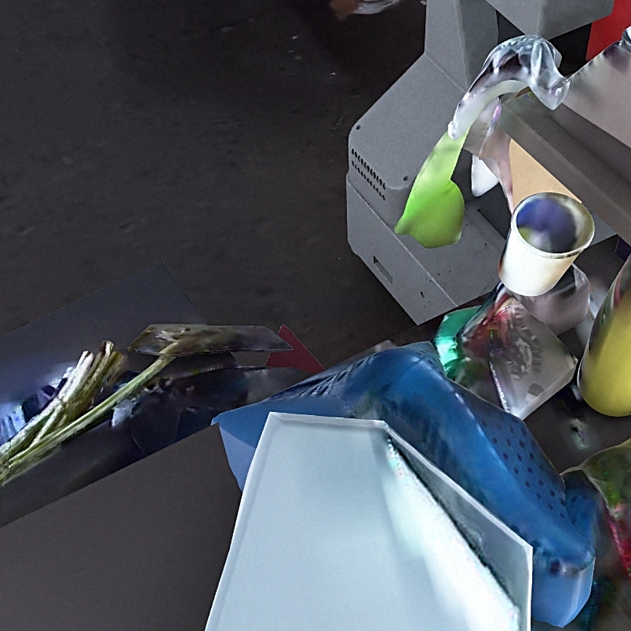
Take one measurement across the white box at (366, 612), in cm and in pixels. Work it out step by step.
Actual size ≈ 27.0 cm
Edge pixels: (214, 600), (530, 625)
Size in pixels = sqrt((530 - 214)^2 + (625 - 600)^2) = 317 px
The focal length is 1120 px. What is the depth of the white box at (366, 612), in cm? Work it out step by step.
Depth = focal length * actual size / size in pixels = 1120 * 27.0 / 317 = 95.4 cm
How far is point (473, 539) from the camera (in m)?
1.003
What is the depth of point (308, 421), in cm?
107.5
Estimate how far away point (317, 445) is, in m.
1.058
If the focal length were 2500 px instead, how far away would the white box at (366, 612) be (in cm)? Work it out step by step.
Depth = focal length * actual size / size in pixels = 2500 * 27.0 / 317 = 212.9 cm
